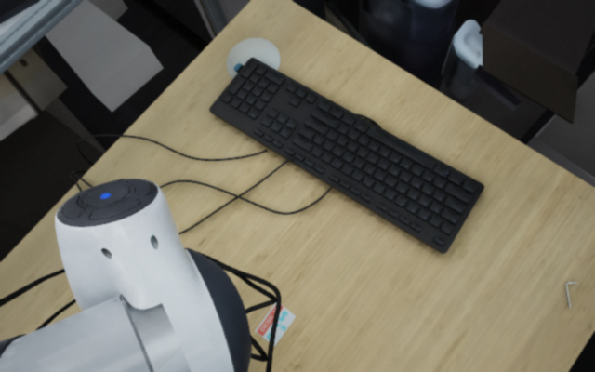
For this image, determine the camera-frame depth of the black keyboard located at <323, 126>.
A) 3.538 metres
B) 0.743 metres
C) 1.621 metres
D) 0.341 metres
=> B) 0.743 metres
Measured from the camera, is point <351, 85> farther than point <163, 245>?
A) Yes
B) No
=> A) Yes
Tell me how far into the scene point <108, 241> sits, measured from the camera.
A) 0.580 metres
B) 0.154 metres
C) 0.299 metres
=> C) 0.299 metres
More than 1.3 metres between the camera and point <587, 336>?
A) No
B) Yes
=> A) No
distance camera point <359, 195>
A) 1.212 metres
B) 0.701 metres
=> B) 0.701 metres
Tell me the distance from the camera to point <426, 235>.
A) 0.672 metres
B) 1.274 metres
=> A) 0.672 metres
